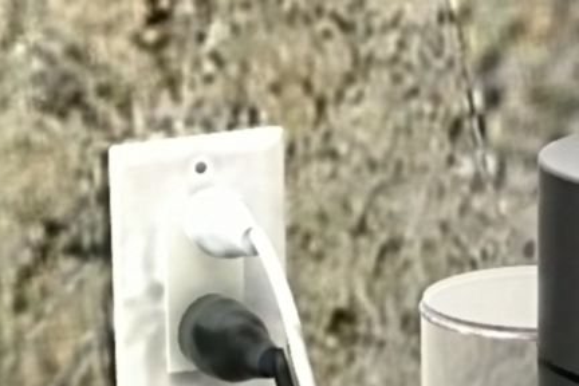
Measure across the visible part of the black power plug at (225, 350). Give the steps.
Actual size ≈ 3.2 cm
Edge pixels: (218, 380), (238, 300)
Apparent size = √((238 - 218)² + (380 - 300)²) = 82 px
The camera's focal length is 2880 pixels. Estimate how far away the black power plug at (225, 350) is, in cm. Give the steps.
Distance = focal length · actual size / apparent size = 2880 · 3.2 / 82 = 112.4 cm
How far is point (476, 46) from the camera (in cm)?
115.2
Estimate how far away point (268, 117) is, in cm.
112.5
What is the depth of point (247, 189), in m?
1.123
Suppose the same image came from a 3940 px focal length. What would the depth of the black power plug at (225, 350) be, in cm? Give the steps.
Distance = focal length · actual size / apparent size = 3940 · 3.2 / 82 = 153.8 cm
